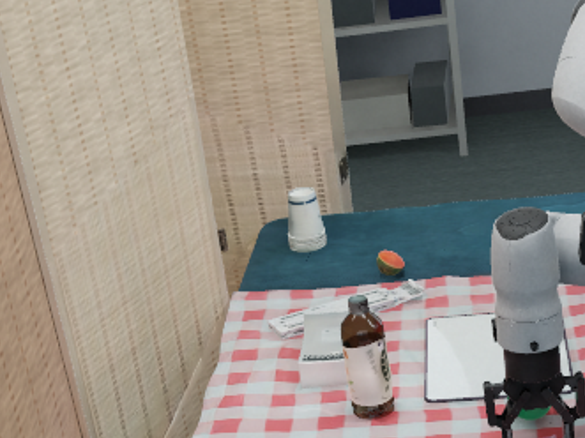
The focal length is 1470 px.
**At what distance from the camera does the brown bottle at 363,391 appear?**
~2.19 metres

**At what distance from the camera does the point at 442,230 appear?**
~2.90 metres

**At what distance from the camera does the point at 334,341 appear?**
~2.38 metres

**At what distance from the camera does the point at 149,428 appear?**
~2.50 metres

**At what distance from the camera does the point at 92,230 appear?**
~2.33 metres

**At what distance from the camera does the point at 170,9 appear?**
~2.49 metres

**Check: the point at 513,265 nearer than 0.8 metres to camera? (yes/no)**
no

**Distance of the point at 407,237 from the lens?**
~2.89 metres

